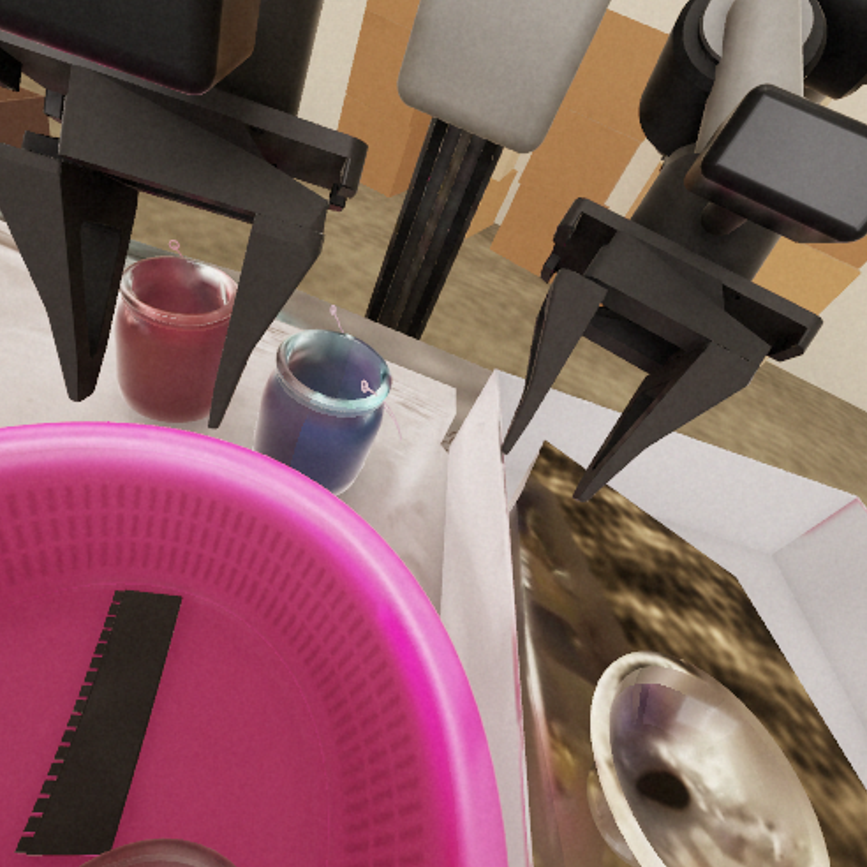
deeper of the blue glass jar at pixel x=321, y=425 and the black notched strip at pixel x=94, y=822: The blue glass jar.
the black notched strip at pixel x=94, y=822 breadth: 0.035 m.
